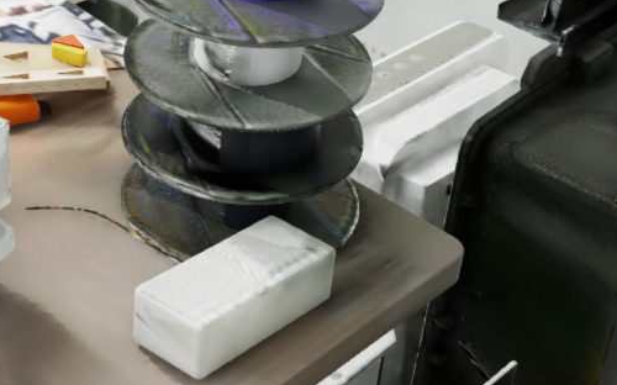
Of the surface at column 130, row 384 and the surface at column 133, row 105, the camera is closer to the surface at column 130, row 384.
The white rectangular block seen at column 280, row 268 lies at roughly 103.7 centimeters from the camera.
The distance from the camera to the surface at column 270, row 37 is 100.9 centimeters.
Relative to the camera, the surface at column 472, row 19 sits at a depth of 232.1 centimeters.
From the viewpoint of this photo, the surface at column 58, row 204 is 116.2 centimeters away.
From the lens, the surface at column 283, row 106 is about 106.5 centimeters away.
